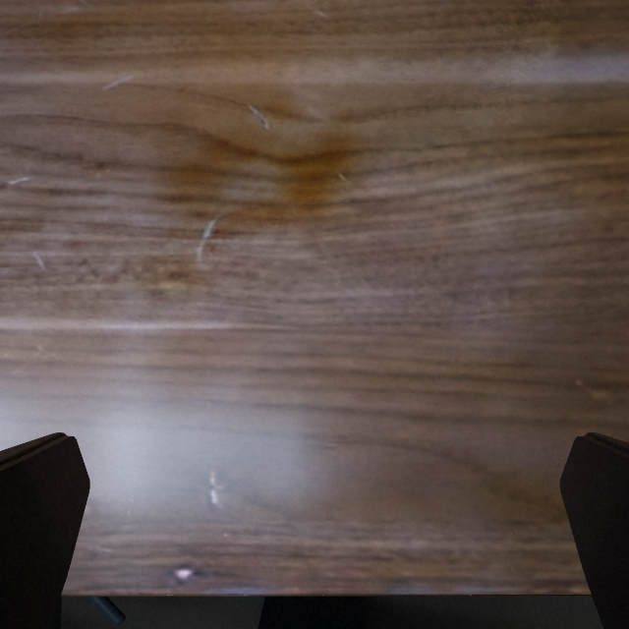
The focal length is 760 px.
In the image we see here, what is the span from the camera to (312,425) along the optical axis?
0.31m

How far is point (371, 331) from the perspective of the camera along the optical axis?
1.037 feet

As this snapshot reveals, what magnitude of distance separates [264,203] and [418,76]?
0.285 ft

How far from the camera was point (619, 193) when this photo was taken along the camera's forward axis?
0.32 meters

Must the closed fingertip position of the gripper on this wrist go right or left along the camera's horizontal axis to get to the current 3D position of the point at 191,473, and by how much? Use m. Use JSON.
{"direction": "left", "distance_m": 0.052}

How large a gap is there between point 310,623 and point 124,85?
847 millimetres

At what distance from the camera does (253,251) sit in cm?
31.9

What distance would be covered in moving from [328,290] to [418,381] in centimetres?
5.3

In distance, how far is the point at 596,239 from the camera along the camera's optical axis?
320 millimetres

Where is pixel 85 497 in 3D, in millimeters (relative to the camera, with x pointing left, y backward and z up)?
(32, -106, -26)

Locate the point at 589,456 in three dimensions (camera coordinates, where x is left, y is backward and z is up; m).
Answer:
(-0.035, -0.097, -0.018)

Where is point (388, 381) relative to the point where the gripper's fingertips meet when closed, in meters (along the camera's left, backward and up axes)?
(-0.029, -0.209, -0.008)

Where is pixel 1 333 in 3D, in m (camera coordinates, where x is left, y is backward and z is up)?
(0.131, -0.316, -0.008)

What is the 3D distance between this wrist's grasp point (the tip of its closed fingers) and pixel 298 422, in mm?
209

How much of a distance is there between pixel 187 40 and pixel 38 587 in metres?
0.28

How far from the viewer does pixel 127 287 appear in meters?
0.32

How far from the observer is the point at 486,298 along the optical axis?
318 mm

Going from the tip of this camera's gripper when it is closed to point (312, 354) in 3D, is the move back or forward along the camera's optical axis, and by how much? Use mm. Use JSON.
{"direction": "forward", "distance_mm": 210}

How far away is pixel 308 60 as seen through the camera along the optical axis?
32.8 centimetres

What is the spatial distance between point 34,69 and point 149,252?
0.10 m

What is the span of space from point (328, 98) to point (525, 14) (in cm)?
9.4

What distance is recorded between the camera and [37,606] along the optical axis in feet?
0.29
